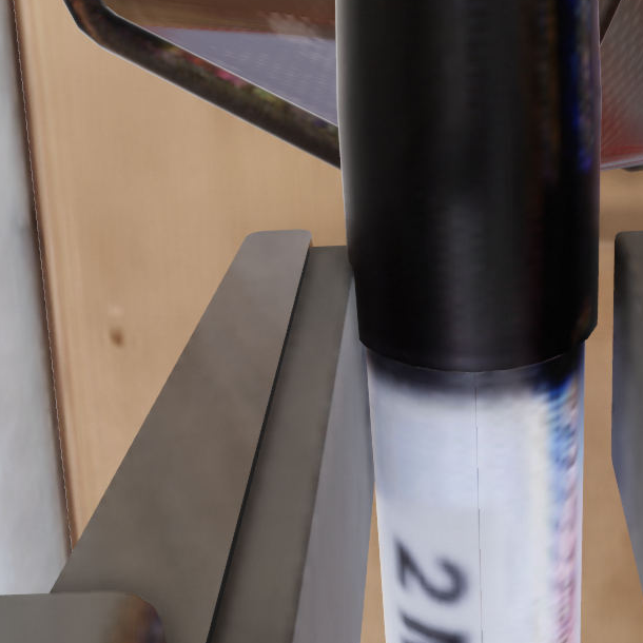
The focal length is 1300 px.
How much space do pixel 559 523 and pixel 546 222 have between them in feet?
0.07

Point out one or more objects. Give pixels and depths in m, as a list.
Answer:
- black capped whiteboard marker (469, 547): 0.085 m

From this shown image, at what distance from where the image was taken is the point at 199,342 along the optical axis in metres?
0.07

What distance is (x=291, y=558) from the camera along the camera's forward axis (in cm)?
5.2

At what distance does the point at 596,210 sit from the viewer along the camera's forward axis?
0.08 meters

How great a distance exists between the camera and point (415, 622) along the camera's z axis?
0.09 metres

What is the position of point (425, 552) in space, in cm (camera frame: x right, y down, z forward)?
(0.7, 1.6, 8.6)

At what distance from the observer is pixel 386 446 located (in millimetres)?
86

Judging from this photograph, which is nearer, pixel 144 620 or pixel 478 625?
pixel 144 620

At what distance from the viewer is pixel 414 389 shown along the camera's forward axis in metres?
0.08

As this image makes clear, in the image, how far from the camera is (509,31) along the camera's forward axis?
2.77 inches

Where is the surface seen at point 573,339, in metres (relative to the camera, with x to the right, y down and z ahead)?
(0.016, 0.001, 0.080)

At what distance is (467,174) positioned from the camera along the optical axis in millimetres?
73

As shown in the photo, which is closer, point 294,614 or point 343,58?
point 294,614
